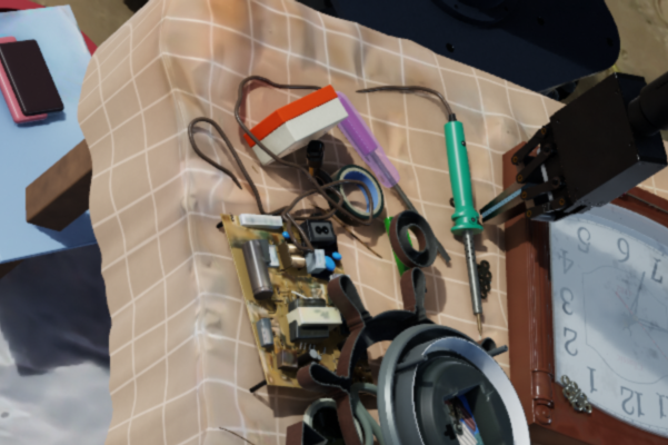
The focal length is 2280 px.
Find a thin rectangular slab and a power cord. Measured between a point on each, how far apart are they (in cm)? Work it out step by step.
Thin rectangular slab: at (32, 83), depth ~ 248.1 cm
Power cord: at (317, 149), depth ~ 212.7 cm
Gap across the image ~ 32.4 cm
Depth gap = 248.1 - 212.7 = 35.4 cm
Straight-line distance = sqrt(gap across the image**2 + depth gap**2) = sqrt(32.4**2 + 35.4**2) = 48.0 cm
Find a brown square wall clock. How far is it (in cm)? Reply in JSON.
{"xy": [658, 297], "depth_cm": 234.6}
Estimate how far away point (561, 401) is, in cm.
220.3
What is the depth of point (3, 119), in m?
2.46
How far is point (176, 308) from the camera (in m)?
2.04
